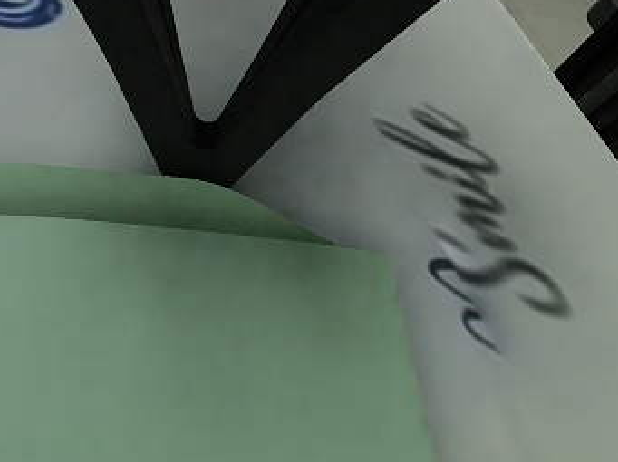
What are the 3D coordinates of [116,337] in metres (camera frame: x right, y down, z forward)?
(-0.039, 0.022, 0.066)

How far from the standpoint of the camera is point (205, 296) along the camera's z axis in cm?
7.8

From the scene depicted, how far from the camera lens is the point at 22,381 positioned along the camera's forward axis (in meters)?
0.055

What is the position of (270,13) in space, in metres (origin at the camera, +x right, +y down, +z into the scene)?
(-0.020, -0.085, 0.170)

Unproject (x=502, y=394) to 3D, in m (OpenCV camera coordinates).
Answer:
(0.048, 0.045, 0.107)

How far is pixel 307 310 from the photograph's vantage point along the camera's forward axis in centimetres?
8.7

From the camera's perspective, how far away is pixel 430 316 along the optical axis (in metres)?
0.113

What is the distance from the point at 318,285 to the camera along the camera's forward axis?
0.091 metres

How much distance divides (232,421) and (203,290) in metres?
0.028

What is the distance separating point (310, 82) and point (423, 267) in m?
0.072

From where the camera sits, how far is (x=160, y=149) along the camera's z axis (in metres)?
0.078

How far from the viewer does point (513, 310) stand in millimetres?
126

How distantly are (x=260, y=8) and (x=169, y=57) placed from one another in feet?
0.388

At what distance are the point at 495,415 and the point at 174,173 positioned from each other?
100 mm

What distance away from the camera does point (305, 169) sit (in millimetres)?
127

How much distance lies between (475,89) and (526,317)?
105 mm

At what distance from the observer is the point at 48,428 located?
0.174 ft
